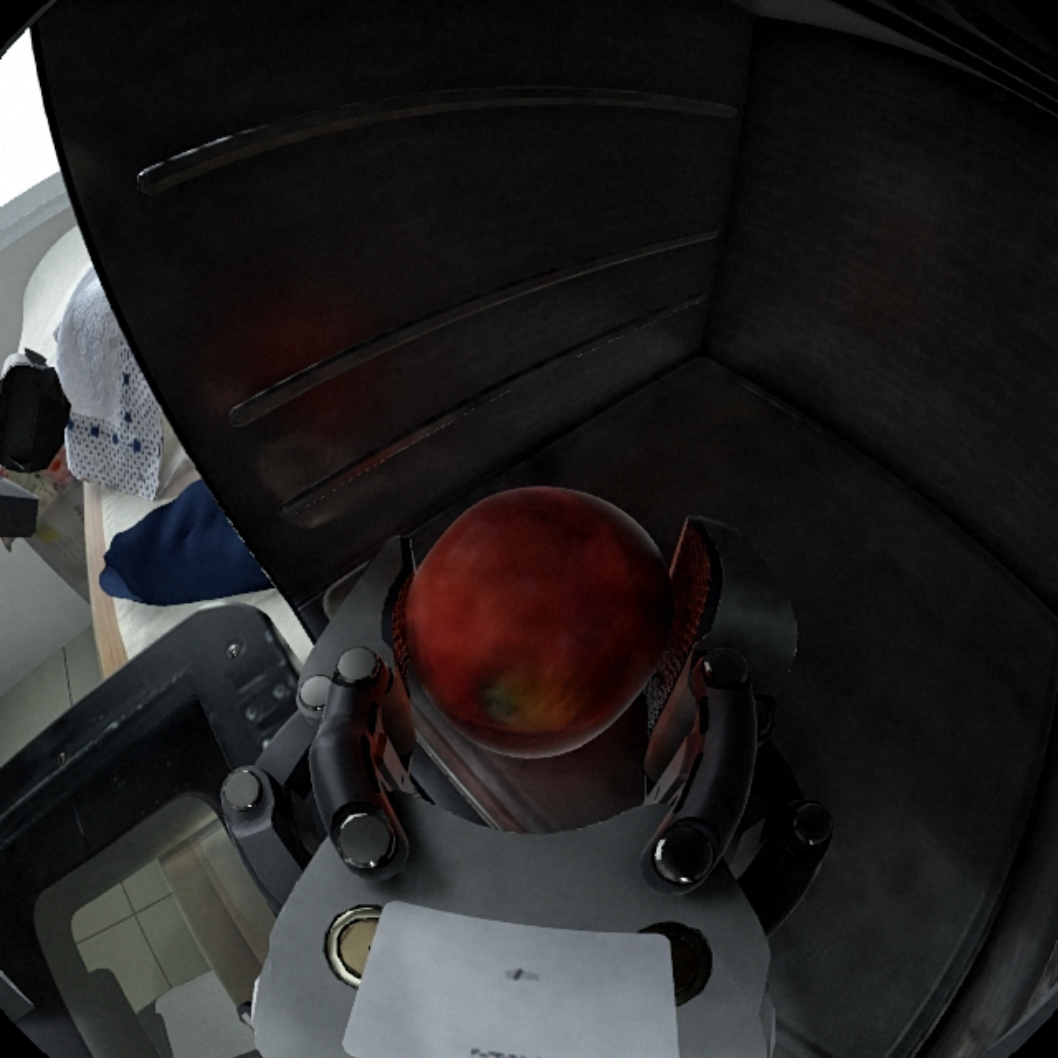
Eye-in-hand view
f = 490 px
Edge to edge, the red fruit spans 5.1 centimeters.
The distance between the lens and the red fruit is 8.5 centimeters.
